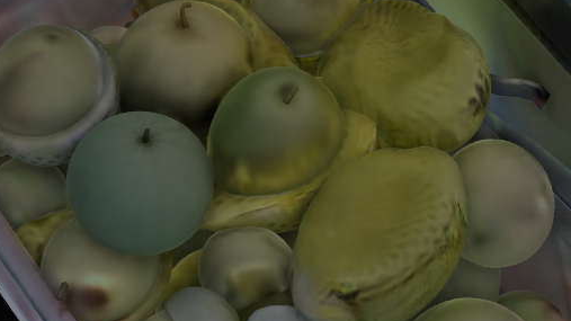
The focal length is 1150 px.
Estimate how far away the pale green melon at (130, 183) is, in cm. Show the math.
Real size ≈ 10.1 cm
Edge pixels: (66, 183), (213, 183)
Size in the image = 213 - 66 = 147 px
Depth = focal length · real size / size in the image = 1150 · 10.1 / 147 = 79.0 cm
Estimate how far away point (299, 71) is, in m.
0.806
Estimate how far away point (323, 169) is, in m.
0.793
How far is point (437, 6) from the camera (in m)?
0.960
